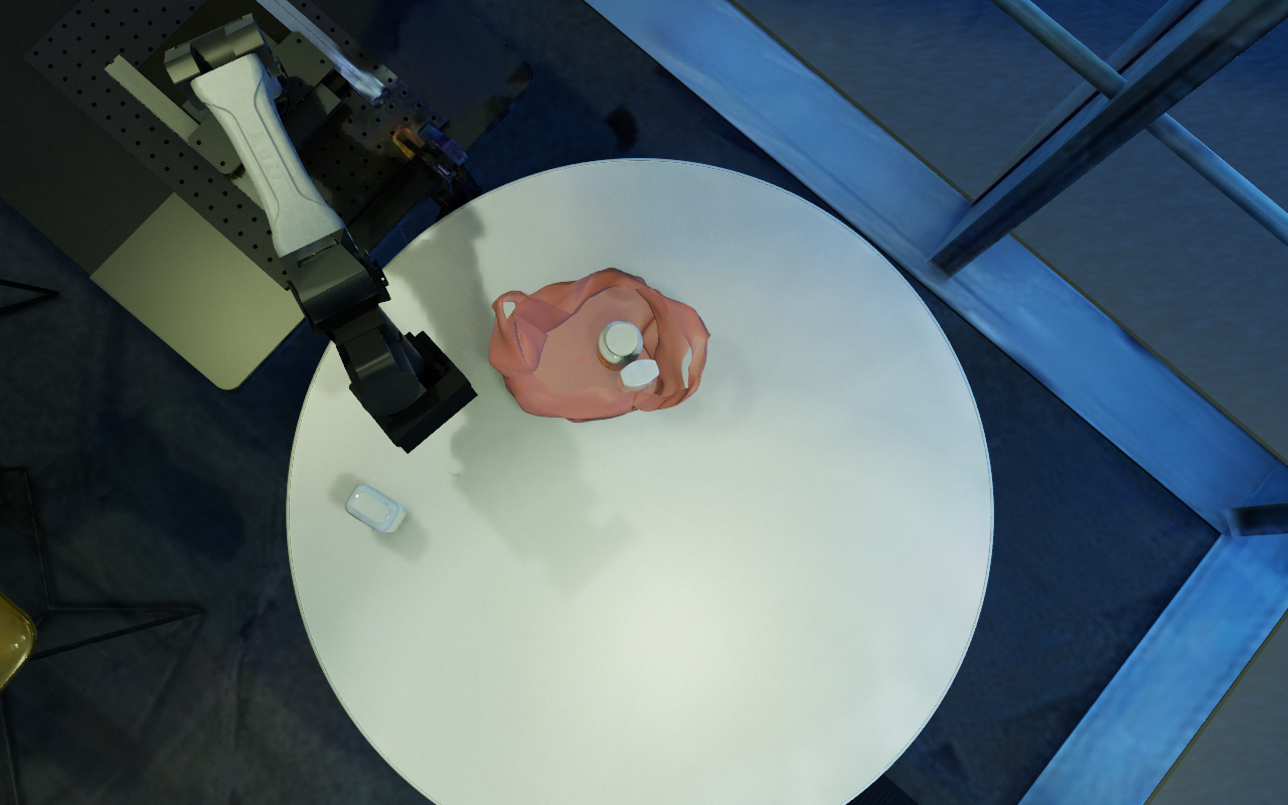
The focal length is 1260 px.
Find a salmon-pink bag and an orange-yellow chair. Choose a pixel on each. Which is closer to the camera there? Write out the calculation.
Salmon-pink bag: pixel (542, 325), depth ≈ 155.4 cm
Orange-yellow chair: pixel (14, 640), depth ≈ 184.1 cm
Comparison: 155.4 < 184.1
Closer to the camera: salmon-pink bag
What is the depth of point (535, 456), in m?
1.613
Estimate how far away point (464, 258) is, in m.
1.634
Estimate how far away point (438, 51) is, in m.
1.681
